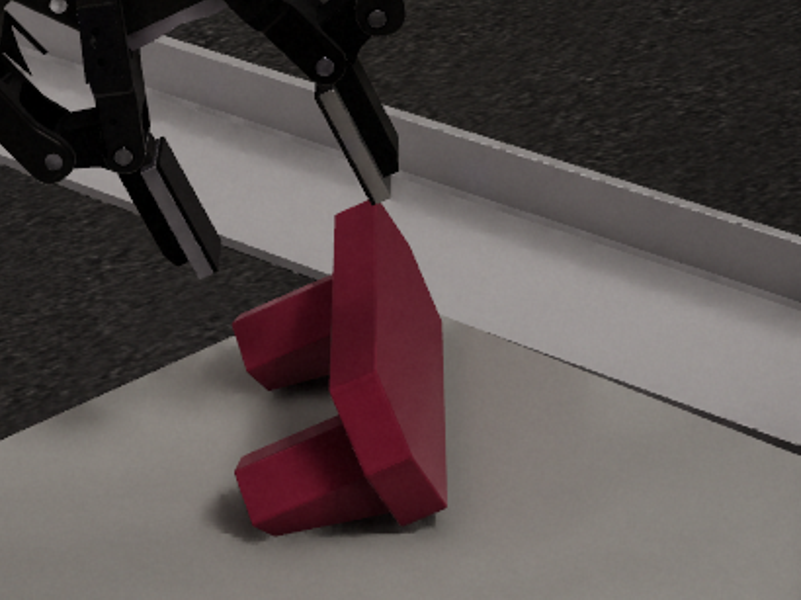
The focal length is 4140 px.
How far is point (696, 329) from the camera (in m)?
1.380
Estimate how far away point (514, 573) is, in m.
1.126
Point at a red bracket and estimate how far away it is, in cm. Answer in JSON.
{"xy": [403, 409], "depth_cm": 115.1}
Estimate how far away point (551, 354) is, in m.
1.366
